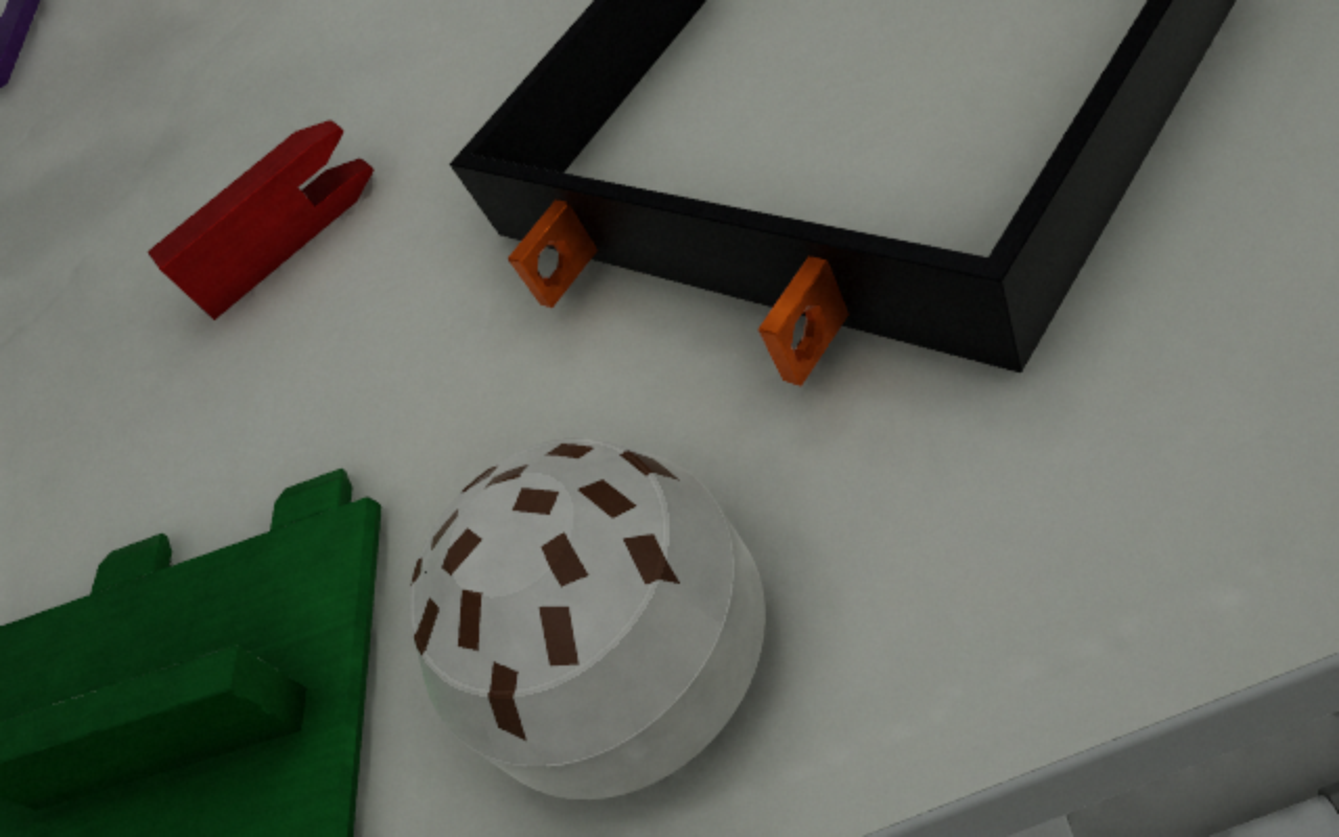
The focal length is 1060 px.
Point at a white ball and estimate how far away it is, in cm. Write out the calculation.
Pixel: (601, 570)
Opposite edges: (441, 515), (732, 713)
Size in the image = √((732 - 441)² + (713 - 515)²) = 352 px
Actual size ≈ 4.7 cm
Depth = focal length × actual size / size in the image = 1060 × 4.7 / 352 = 14.2 cm
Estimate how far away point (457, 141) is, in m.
0.275
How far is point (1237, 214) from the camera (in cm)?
16.9
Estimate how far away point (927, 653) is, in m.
0.146
